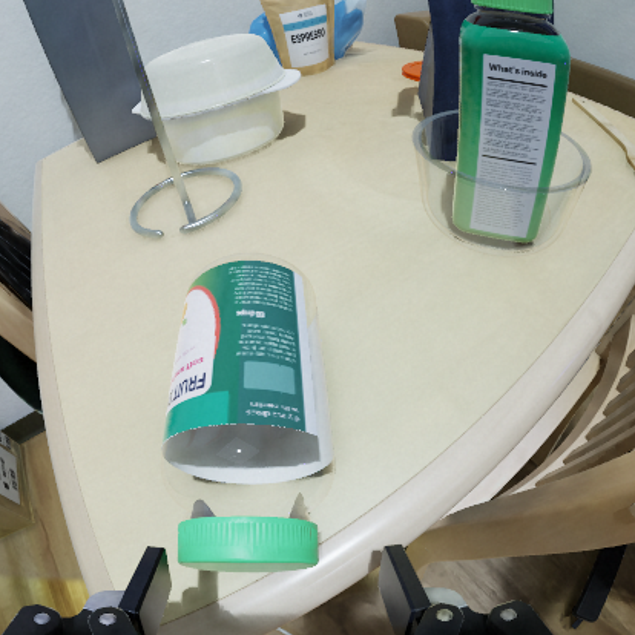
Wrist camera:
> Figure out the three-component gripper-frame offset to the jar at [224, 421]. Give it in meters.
Left: 0.019 m, up: 0.054 m and forward: 0.014 m.
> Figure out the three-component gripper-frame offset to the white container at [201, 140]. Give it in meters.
Left: 0.089 m, up: 0.289 m and forward: 0.327 m.
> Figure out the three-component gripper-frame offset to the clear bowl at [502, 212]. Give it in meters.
Right: 0.155 m, up: 0.156 m and forward: 0.102 m.
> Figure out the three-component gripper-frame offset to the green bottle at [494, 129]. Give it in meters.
Right: 0.148 m, up: 0.211 m and forward: 0.090 m.
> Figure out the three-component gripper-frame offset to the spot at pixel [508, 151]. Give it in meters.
Right: 0.161 m, up: 0.198 m and forward: 0.095 m.
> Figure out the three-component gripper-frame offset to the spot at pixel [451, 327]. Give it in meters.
Right: 0.119 m, up: 0.078 m and forward: 0.116 m.
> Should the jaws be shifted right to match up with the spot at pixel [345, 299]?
Yes.
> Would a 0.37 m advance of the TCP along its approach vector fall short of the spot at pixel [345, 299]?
No.
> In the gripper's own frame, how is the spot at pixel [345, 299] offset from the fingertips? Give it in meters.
Right: 0.052 m, up: 0.097 m and forward: 0.153 m.
